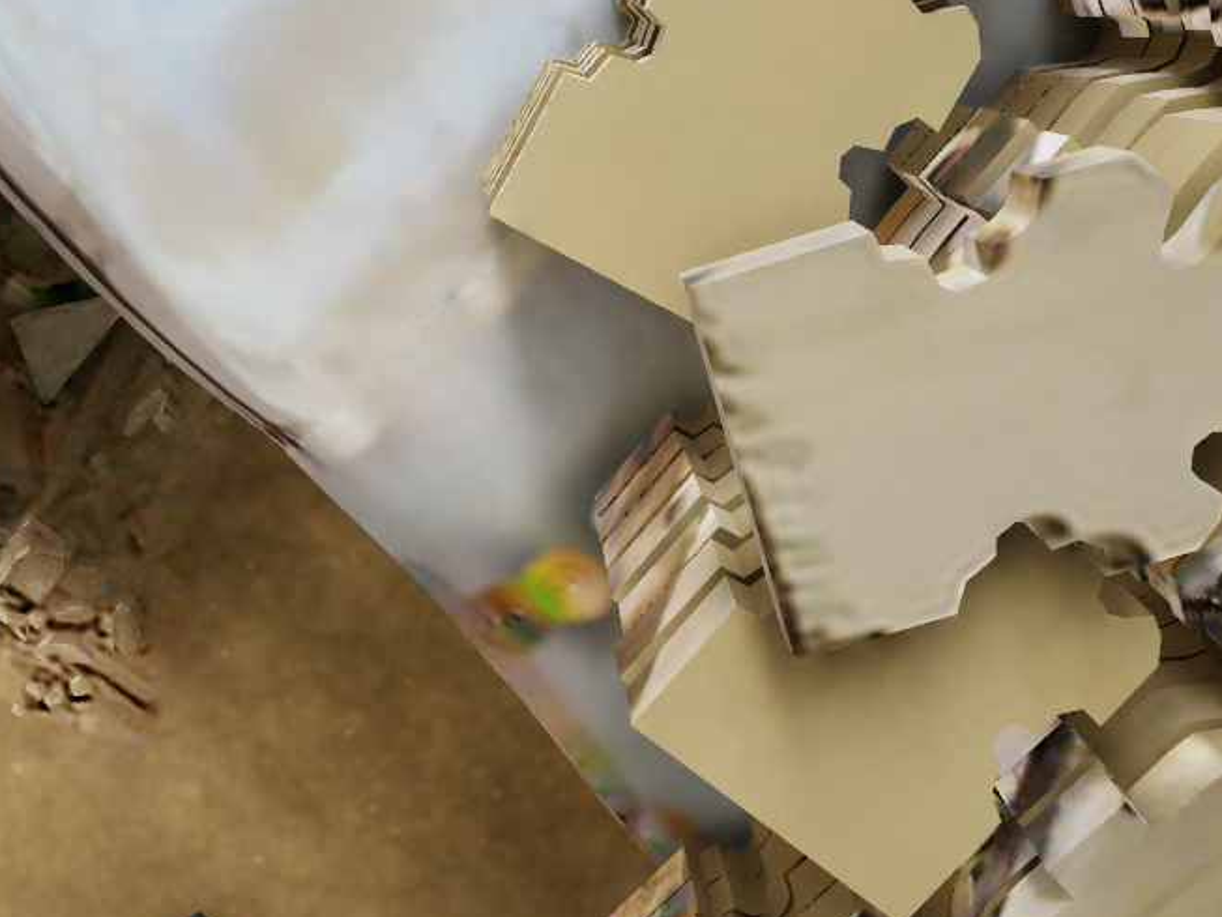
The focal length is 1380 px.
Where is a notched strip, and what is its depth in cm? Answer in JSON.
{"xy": [835, 337], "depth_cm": 21.0}
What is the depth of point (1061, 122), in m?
0.267
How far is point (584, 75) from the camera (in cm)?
26.0
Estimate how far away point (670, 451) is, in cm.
30.5
